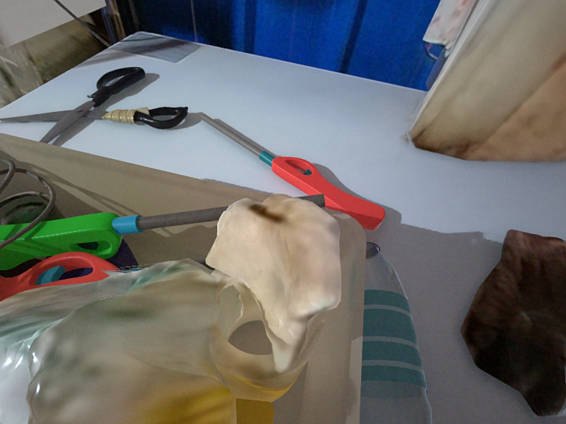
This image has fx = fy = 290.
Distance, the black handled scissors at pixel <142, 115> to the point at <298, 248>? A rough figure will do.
Around 14 in
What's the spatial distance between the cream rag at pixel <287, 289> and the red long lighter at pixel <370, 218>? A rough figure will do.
Around 8 in
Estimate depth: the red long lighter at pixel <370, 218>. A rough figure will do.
Around 12 in
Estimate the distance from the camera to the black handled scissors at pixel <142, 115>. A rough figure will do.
Around 15 in
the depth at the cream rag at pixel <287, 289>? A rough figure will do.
Around 5 in
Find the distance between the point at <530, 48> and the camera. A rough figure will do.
Around 11 in
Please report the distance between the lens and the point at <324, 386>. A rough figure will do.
Around 6 in
